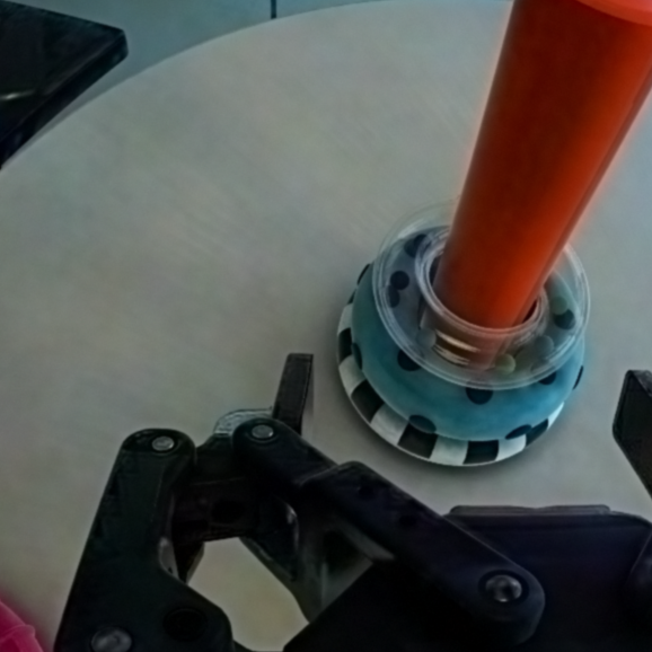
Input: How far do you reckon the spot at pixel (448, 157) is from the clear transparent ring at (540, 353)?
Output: ~18.4 centimeters.
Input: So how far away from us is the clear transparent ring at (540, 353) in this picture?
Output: ~20.1 centimeters.
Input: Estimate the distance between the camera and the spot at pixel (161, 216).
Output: ~32.0 centimeters.
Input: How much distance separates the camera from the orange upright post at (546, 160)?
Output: ~14.6 centimeters.
